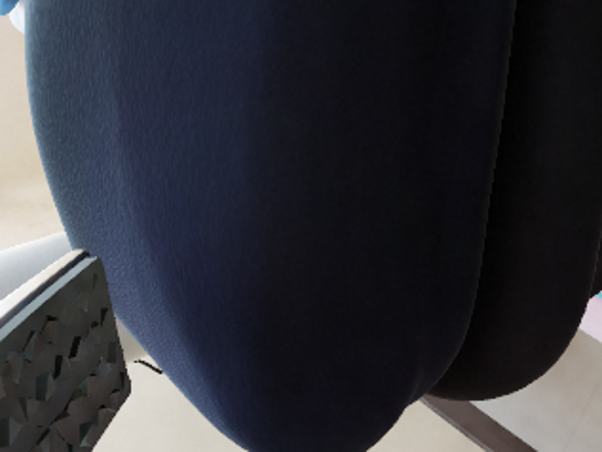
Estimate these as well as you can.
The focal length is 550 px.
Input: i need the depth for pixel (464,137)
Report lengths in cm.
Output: 7.4
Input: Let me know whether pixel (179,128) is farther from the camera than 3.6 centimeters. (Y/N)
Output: Y.
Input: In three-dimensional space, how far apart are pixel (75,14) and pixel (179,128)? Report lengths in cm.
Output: 5.6
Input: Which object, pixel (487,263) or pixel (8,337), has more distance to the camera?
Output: pixel (487,263)
